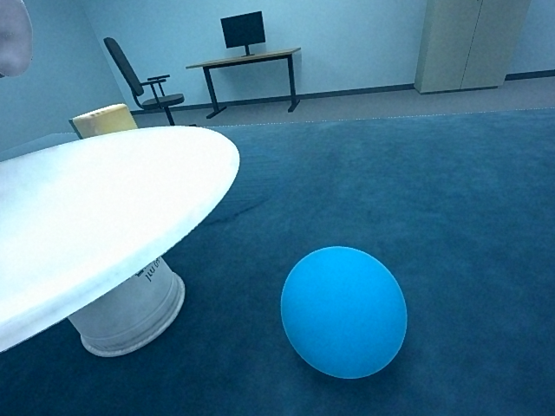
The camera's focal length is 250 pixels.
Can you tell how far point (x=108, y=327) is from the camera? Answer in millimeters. 149 mm.
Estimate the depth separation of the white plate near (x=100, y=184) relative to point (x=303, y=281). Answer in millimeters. 46 mm.
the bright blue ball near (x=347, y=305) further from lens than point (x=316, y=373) No.
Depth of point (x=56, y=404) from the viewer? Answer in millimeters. 141 mm.
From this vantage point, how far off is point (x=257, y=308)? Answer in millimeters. 175 mm.
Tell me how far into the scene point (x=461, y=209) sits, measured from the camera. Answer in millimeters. 232 mm.
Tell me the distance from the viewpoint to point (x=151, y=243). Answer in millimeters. 80 mm.
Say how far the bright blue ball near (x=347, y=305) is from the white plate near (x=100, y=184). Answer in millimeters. 166 mm.
